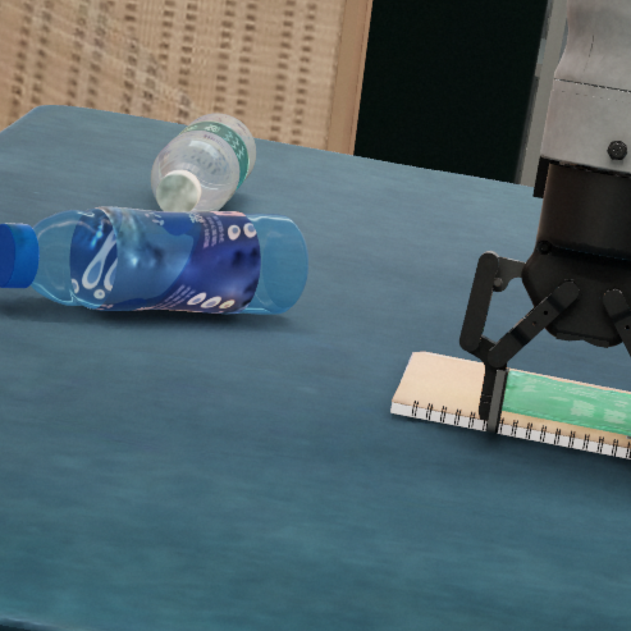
> Camera-to-white bottle cap seen at <181, 193> range?
Options: 10 feet | 7 feet | 16 feet | 24 feet
7 feet
> Which one is less deep in the scene, pixel <515, 200> or the blue bottle seen at <155, 274>?
Options: pixel <515, 200> | the blue bottle seen at <155, 274>
the blue bottle seen at <155, 274>
> Is pixel <174, 282> or pixel <495, 196> the nearer one?
Options: pixel <174, 282> | pixel <495, 196>
pixel <174, 282>
> What's the 3D distance the blue bottle seen at <155, 274> to the white bottle cap seen at <181, 193>? A rough figure will do.
1 foot.
> Quick one: depth of pixel <586, 251>?
Options: 11 feet | 5 feet | 2 feet | 24 feet
5 feet
> depth of pixel <22, 307>
Options: 6 feet | 10 feet
6 feet
> Find the depth of pixel <365, 411>.
Options: 9 feet | 3 feet | 5 feet
5 feet
> What is the distance between pixel <160, 146> and pixel <22, 307>, measured point to point?
Options: 2 feet | 1 foot
2 feet
